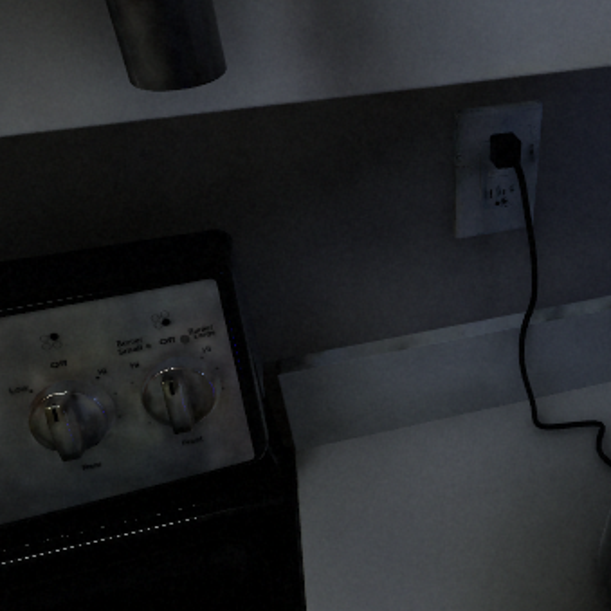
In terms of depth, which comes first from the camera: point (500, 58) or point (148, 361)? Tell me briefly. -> Point (500, 58), it seems.
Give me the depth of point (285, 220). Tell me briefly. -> 20.0 inches, roughly.
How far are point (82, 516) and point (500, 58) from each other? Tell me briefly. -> Around 22.9 inches.
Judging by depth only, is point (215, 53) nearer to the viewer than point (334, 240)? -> yep
